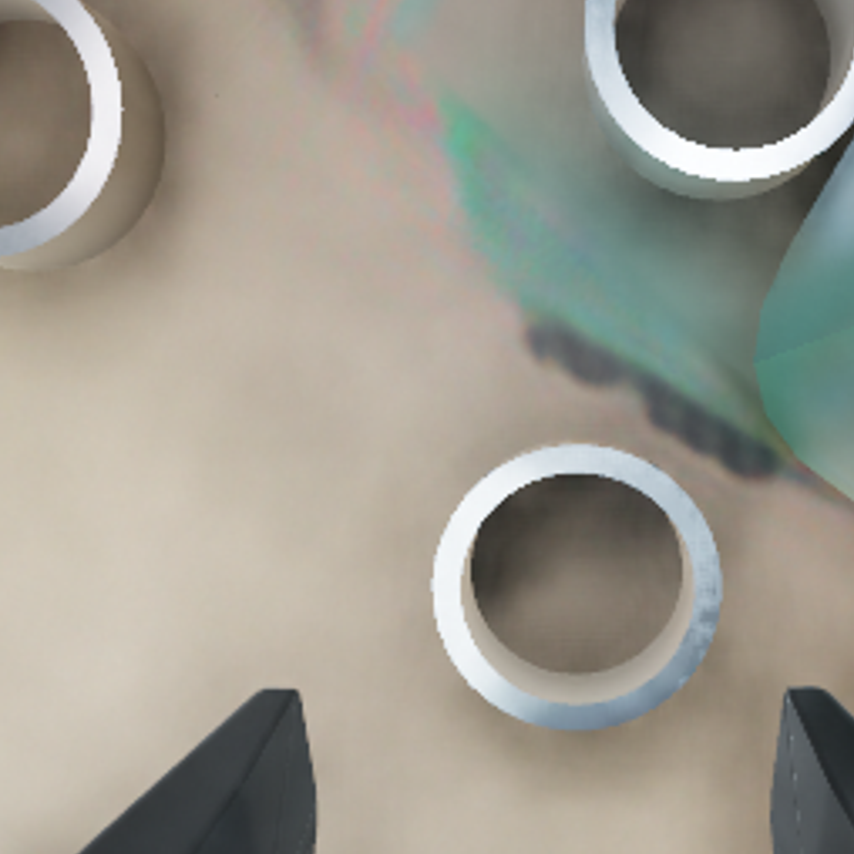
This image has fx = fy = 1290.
the silver ring at pixel (603, 697), width
2.3 cm
From the camera, how far is the silver ring at pixel (603, 697)?
10.7 cm
